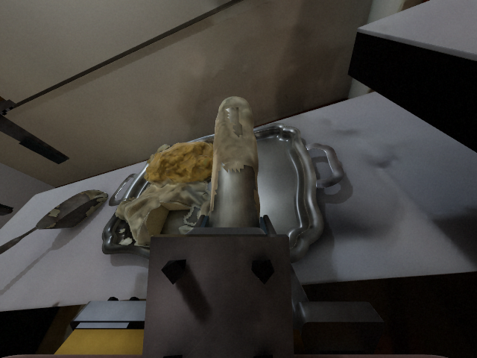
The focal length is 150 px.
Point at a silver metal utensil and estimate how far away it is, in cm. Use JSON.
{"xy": [227, 197], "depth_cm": 12.3}
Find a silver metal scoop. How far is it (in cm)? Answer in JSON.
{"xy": [92, 201], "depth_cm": 42.1}
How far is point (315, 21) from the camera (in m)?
1.004
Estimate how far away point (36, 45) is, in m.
1.001
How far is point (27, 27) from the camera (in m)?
0.937
